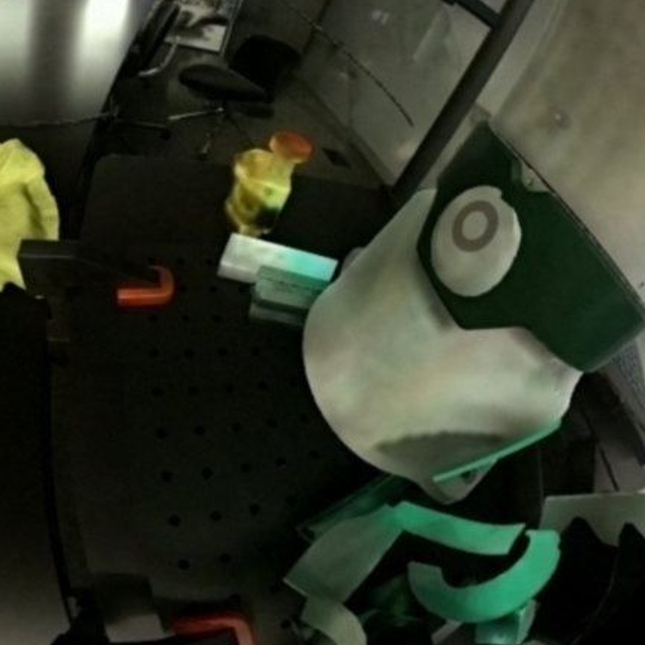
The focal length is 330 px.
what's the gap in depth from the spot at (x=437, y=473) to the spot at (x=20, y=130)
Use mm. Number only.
130
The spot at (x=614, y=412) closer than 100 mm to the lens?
No.
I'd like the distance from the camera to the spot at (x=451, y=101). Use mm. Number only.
347
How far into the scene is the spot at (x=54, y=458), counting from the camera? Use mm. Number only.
651
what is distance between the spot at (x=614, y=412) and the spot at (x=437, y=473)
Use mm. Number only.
321
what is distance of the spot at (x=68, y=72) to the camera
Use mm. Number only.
417
